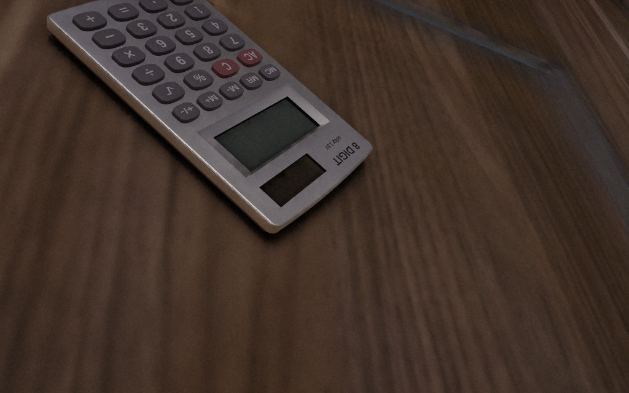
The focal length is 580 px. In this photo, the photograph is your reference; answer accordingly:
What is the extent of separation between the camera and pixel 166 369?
0.117 m

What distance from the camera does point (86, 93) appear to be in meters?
0.154

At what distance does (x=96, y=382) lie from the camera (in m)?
0.109

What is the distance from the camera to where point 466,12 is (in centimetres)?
31.2

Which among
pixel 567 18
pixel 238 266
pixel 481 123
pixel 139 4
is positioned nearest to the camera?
pixel 238 266

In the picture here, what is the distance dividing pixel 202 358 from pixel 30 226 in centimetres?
4.6

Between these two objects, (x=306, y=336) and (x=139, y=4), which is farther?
(x=139, y=4)

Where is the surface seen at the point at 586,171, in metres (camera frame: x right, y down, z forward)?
(0.120, -0.011, 0.258)

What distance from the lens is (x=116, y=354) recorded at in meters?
0.114

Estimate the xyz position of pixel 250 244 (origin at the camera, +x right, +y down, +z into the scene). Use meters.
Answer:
(-0.016, 0.012, 0.146)

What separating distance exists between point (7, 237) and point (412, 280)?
0.336ft

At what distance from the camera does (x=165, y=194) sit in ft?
0.474

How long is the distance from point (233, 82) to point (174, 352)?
83 millimetres

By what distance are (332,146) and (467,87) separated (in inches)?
4.27

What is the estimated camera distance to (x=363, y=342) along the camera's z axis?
143 mm

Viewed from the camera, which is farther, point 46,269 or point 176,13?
point 176,13

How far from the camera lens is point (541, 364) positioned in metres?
0.167

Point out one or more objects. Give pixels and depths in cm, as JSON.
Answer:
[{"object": "calculator", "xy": [271, 110], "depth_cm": 17.5}]
